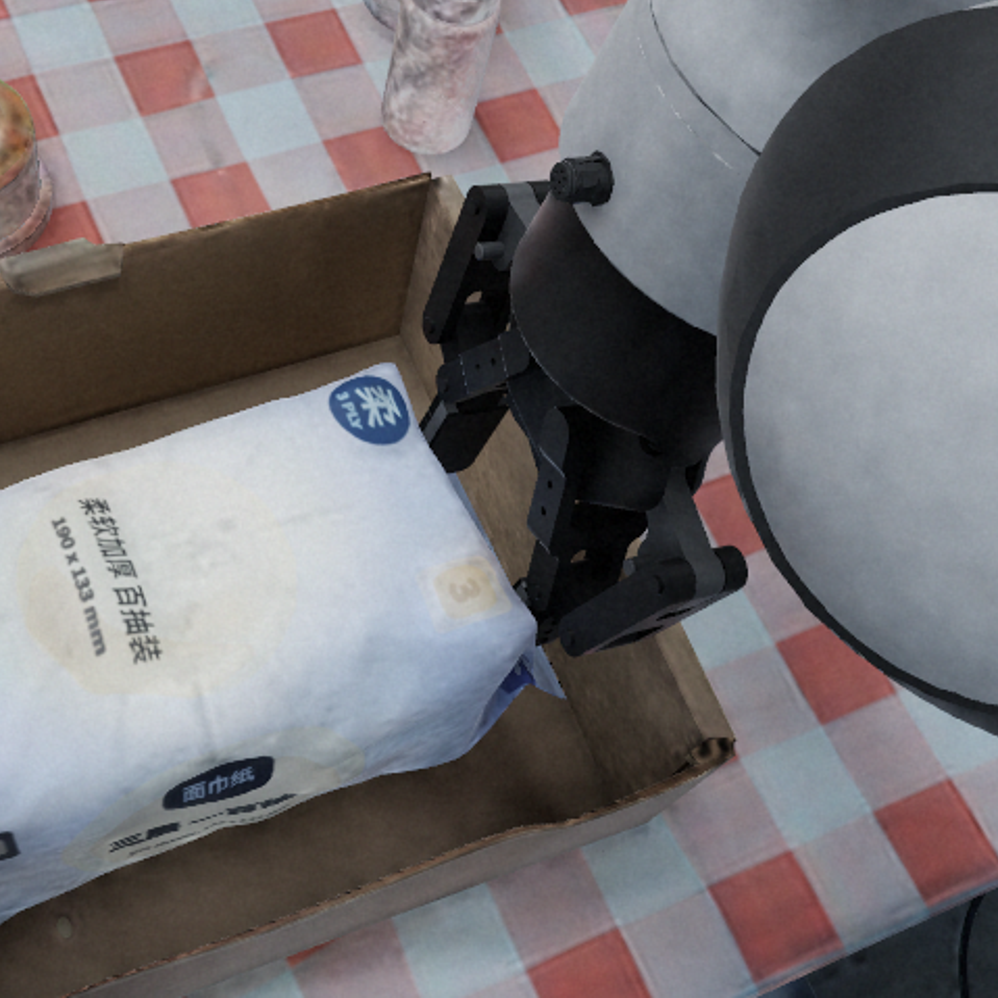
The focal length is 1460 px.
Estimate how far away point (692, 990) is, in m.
0.560
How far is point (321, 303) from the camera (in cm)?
63.5
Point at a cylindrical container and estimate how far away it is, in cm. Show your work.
Pixel: (426, 82)
Edges: (389, 64), (481, 81)
Size in pixels = √((481 − 389)² + (81 − 64)²) = 94 px
True size ≈ 4.5 cm
Depth = focal length × true size ÷ size in pixels = 1460 × 4.5 ÷ 94 = 69.9 cm
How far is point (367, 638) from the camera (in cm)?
41.3
